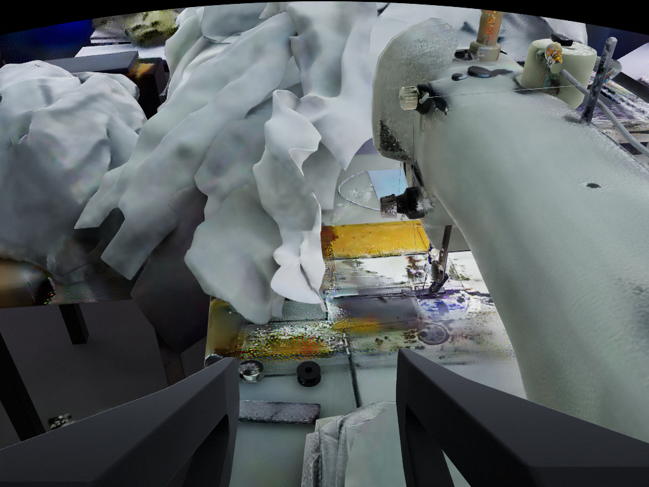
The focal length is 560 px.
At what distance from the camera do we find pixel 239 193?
59.6 centimetres

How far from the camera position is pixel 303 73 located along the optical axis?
0.749m

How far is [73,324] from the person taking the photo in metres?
1.401

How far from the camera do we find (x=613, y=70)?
0.399m

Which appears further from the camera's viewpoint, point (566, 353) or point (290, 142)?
point (290, 142)

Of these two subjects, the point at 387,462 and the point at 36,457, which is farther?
the point at 387,462

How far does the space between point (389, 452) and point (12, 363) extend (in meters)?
0.963

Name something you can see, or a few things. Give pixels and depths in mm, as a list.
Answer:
- pale grey garment (251, 249): 512 mm
- black bobbin (308, 371): 423 mm
- grey rectangular bar (257, 408): 394 mm

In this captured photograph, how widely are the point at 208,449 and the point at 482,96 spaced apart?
268 mm

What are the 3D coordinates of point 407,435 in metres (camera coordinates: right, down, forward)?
(0.017, 0.040, 0.117)

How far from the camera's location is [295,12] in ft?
2.519

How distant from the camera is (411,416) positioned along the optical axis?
0.119m

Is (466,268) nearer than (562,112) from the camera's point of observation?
No

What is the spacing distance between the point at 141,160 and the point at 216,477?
2.359 ft

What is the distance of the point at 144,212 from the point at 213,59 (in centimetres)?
30.1

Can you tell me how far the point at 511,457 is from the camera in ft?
0.197

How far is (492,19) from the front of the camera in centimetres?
35.9

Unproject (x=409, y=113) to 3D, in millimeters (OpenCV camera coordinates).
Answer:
(57, -88, 379)
